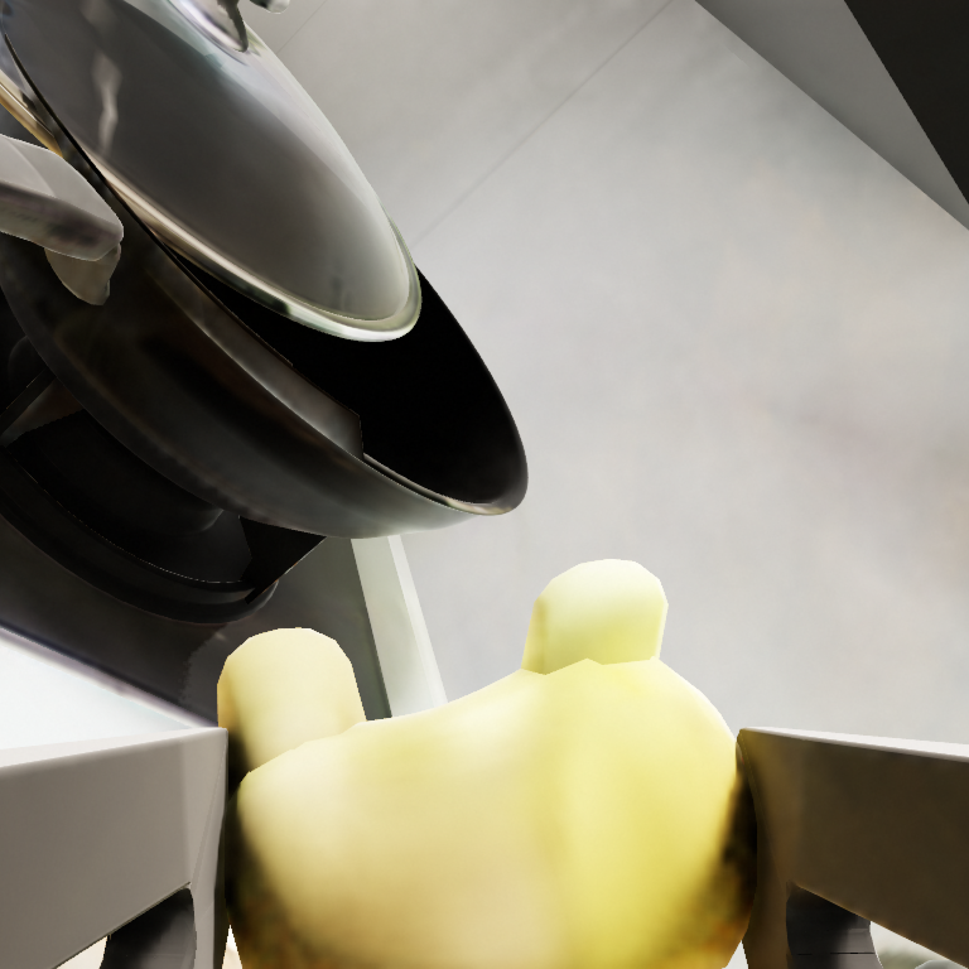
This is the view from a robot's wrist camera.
1. Give me the fingertip distance to the stove pan support at <33, 414>.
roughly 0.414 m
